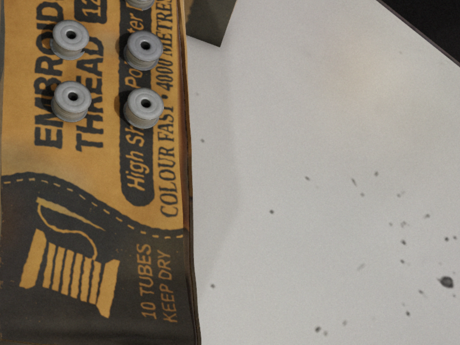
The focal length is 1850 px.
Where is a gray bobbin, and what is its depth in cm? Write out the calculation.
Location: (144, 106)
Edges: (134, 126), (152, 89)
Apparent span = √((152 − 134)² + (126 − 89)²) = 41 px
Real span ≈ 2.4 cm
Distance from the camera = focal length × real span ÷ apparent span = 1850 × 2.4 ÷ 41 = 108.3 cm
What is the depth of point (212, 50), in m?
1.236
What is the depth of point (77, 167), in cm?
105.0
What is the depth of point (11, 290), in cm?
99.9
